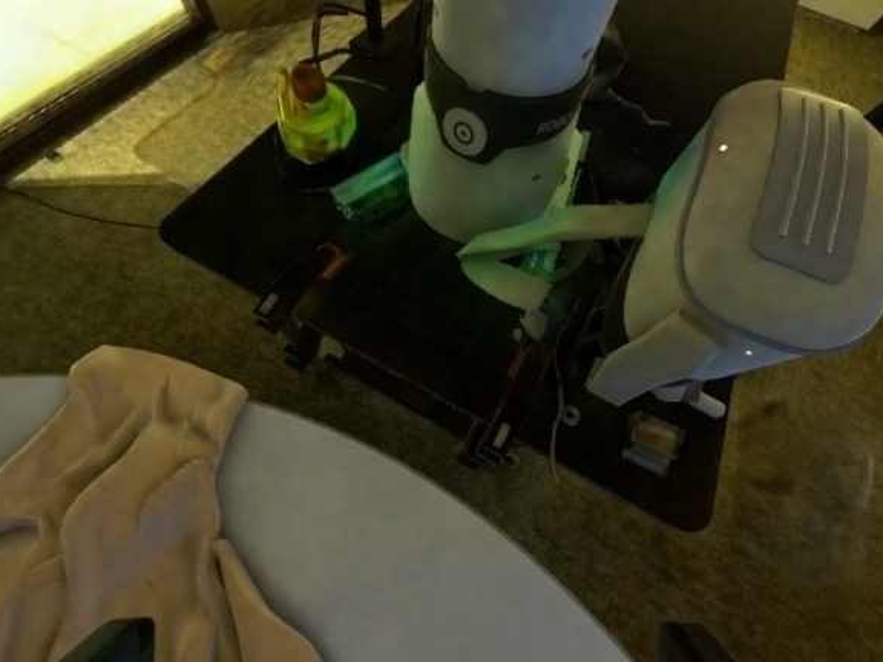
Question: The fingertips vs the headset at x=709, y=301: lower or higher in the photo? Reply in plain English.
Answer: The fingertips are lower in the photo.

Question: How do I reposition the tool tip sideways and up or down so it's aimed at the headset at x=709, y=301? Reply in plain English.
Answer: Slide 0.122 meters to the right and 0.070 meters up.

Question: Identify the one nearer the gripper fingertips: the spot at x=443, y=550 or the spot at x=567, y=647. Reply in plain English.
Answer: Pretty sure it's the spot at x=443, y=550.

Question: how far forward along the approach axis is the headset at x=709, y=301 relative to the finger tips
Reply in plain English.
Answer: Roughly 0.079 meters ahead of the tips.

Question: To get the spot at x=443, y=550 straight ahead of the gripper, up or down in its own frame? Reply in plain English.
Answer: In the gripper's frame, pointing straight at the spot at x=443, y=550 requires the gripper to move down.

